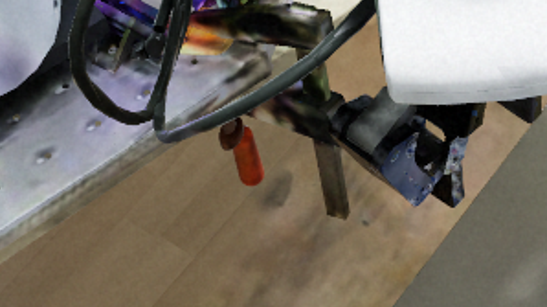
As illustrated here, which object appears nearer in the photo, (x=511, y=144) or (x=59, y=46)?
(x=59, y=46)

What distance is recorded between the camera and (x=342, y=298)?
5.927 ft

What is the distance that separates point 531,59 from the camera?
36.2 cm

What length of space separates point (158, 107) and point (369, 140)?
0.309 ft

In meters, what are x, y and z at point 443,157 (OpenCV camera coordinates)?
(0.067, 0.001, 0.522)

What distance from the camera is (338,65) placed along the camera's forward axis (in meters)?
2.031

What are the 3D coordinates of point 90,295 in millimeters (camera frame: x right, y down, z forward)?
(-252, 195, 1854)

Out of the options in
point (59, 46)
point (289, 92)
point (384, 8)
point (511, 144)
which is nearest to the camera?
point (384, 8)

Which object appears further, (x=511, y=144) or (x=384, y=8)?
(x=511, y=144)

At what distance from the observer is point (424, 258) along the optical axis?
5.993ft

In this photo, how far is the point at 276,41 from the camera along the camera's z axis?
906 millimetres

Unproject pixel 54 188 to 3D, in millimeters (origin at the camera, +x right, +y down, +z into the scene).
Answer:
(-142, 22, 867)

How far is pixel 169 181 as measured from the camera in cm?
194.5

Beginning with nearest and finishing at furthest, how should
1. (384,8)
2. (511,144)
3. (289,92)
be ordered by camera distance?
1. (384,8)
2. (289,92)
3. (511,144)

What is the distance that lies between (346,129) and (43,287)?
1.442m

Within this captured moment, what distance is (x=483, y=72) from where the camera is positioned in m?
0.364

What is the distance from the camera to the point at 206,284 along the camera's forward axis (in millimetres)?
1843

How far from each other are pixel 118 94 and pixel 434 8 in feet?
1.829

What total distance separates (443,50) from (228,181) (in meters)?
1.574

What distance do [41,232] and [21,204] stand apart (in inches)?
1.02

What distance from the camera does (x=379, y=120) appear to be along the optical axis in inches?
18.80

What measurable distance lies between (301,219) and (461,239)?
1.117 meters

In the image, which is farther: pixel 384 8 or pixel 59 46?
pixel 59 46
